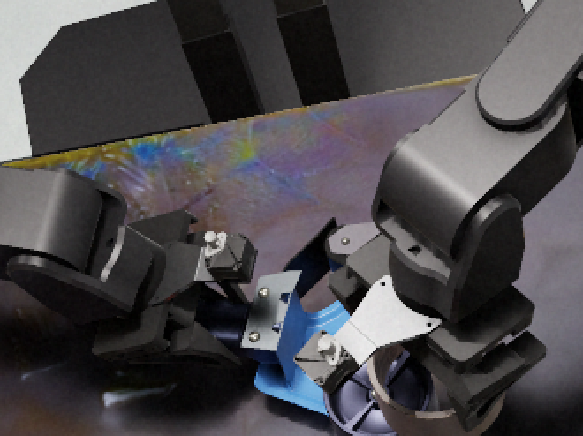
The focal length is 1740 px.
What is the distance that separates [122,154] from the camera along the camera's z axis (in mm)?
1422

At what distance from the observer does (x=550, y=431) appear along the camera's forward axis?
1243 mm

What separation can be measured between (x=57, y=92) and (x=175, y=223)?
933 millimetres

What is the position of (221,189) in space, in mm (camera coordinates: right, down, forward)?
(-55, -22, 1390)

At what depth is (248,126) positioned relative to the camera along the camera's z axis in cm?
141.5

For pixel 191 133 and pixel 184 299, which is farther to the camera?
pixel 191 133

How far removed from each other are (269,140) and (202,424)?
24.7 cm

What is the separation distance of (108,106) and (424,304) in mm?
1142

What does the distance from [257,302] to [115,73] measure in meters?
0.938

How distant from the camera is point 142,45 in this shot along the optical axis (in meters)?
2.124

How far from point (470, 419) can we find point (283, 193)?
365 millimetres

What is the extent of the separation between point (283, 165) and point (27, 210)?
30.4 centimetres

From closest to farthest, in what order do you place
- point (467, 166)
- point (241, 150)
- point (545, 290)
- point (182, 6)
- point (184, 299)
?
point (467, 166), point (184, 299), point (545, 290), point (241, 150), point (182, 6)

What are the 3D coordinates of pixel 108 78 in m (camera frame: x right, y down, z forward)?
(-0.218, -0.167, 2.108)

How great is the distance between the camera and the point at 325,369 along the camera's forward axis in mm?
982

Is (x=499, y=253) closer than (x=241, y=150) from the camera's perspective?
Yes

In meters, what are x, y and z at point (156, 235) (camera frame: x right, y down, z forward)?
(-0.093, 0.012, 1.221)

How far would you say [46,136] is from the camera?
208.1cm

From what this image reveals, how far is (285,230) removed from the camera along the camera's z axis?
1362 mm

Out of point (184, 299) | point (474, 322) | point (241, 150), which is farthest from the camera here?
point (241, 150)

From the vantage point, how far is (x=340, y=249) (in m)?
1.229

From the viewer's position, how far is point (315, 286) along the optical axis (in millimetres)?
1333

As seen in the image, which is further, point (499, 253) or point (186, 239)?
point (186, 239)
